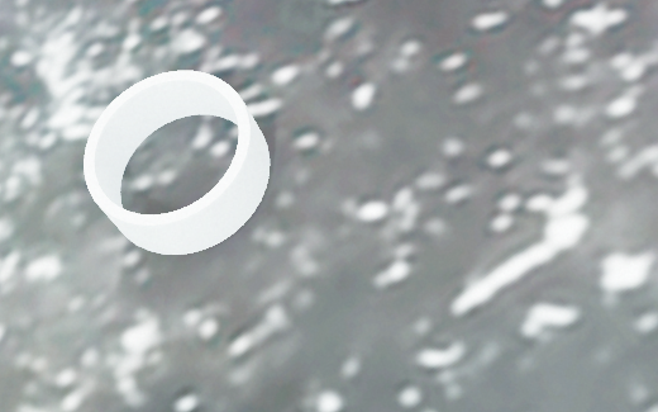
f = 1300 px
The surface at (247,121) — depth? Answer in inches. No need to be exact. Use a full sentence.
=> The camera sees the surface at (247,121) at a depth of 6 inches.
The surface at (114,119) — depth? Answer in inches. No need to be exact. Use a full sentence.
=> The camera sees the surface at (114,119) at a depth of 6 inches.
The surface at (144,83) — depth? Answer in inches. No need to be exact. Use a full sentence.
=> The camera sees the surface at (144,83) at a depth of 6 inches.
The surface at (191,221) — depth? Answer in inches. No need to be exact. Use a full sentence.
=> The camera sees the surface at (191,221) at a depth of 6 inches.
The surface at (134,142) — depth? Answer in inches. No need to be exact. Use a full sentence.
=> The camera sees the surface at (134,142) at a depth of 6 inches.
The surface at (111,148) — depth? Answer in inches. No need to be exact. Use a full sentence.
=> The camera sees the surface at (111,148) at a depth of 6 inches.
